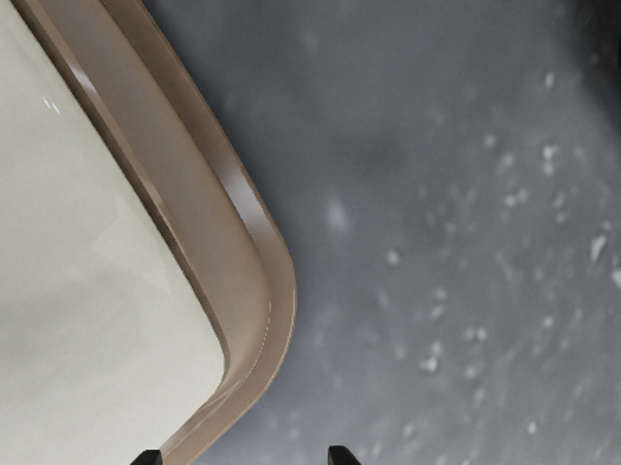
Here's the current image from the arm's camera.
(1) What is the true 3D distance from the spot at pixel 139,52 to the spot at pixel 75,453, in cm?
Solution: 11.1cm
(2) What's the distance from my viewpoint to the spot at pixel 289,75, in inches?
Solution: 8.1in
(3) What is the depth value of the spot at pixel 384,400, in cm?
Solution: 24.6cm
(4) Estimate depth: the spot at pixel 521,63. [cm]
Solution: 24.9cm
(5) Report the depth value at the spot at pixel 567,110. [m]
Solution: 0.264m
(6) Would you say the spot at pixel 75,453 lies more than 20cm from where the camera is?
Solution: nope
